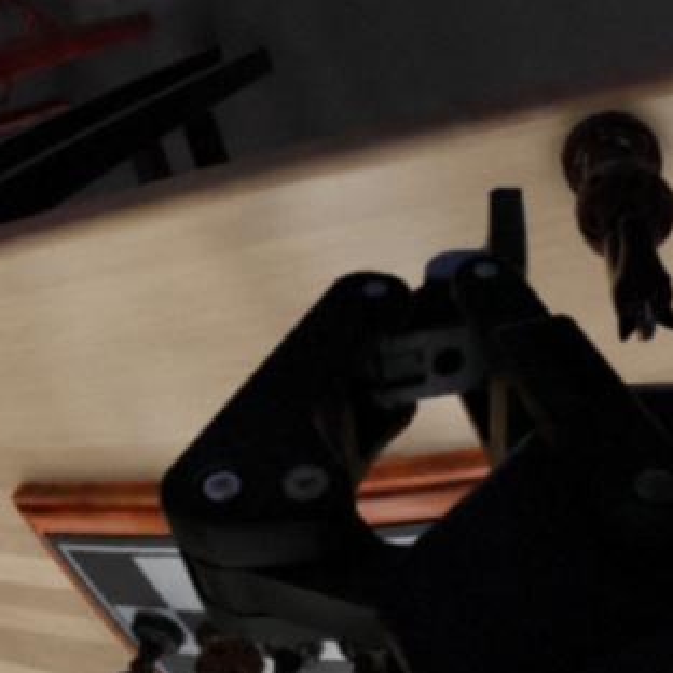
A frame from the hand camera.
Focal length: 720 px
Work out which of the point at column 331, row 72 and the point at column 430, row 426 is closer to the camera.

The point at column 430, row 426.

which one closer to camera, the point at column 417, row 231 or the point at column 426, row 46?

The point at column 417, row 231.

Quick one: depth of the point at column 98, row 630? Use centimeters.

Approximately 42.6 centimeters.

